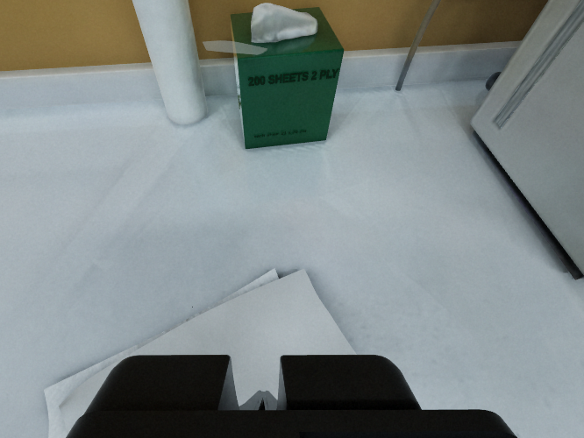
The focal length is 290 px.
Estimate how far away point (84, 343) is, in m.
0.26
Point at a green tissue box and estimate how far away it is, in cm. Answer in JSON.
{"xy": [267, 75], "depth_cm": 31.8}
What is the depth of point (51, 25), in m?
0.39
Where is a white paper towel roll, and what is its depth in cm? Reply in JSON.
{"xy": [164, 8], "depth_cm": 31.0}
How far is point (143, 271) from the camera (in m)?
0.30
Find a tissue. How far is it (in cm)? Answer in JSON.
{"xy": [302, 24], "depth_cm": 31.3}
